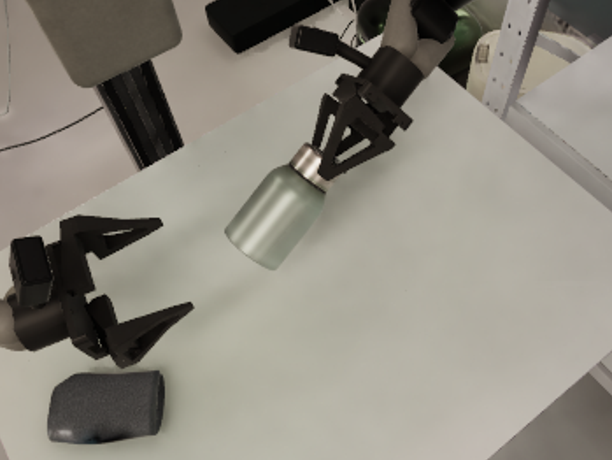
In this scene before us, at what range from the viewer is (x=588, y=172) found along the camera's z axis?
0.982 m

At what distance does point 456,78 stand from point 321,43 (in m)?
1.368

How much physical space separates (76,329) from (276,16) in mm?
1752

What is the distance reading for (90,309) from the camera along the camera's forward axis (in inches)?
22.54

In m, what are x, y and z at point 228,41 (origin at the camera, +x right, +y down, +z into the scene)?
(-0.265, -0.649, 2.067)

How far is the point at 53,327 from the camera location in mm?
534

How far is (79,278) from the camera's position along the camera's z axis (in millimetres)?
535

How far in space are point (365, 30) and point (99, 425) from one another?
1.501m

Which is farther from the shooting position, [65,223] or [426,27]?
[426,27]

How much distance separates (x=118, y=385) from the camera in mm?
709

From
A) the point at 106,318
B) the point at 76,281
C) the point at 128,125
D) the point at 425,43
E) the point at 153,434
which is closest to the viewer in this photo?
the point at 76,281

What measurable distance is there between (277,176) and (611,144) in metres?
0.672

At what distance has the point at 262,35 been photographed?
2089mm

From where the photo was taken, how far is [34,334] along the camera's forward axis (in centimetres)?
53.2

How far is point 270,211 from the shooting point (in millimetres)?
612

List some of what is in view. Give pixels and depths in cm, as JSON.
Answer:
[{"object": "green metal bottle", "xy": [286, 209], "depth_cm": 61.1}]

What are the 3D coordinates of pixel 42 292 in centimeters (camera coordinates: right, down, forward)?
(-20.5, 4.8, 47.4)

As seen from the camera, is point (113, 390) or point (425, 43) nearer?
point (425, 43)
